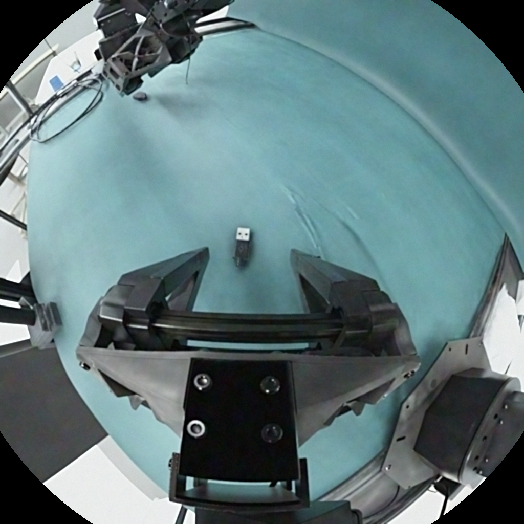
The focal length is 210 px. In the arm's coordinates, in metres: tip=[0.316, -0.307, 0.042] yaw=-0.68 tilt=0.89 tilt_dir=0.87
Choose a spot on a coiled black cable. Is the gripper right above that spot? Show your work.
Coiled black cable: pixel (83, 114)
Spot straight below the gripper: (249, 264)
Gap right in the picture ≈ -0.337 m
Gap up in the picture ≈ 0.286 m
Picture right, in the arm's axes = (cos(yaw), sin(yaw)) = (cos(-0.68), sin(-0.68)) = (0.778, -0.629)
Picture up, in the arm's axes = (-sin(yaw), cos(yaw)) = (0.629, 0.778)
Move = gap right * picture right + gap up * picture up = -0.337 * (0.778, -0.629) + 0.286 * (0.629, 0.778) = (-0.082, 0.434) m
New position = tip + move = (0.316, -0.307) + (-0.082, 0.434) = (0.234, 0.127) m
Distance to move = sqrt((-0.082)^2 + 0.434^2) = 0.442 m
Lined up (within 0.02 m)? 0.442 >= 0.02, so no
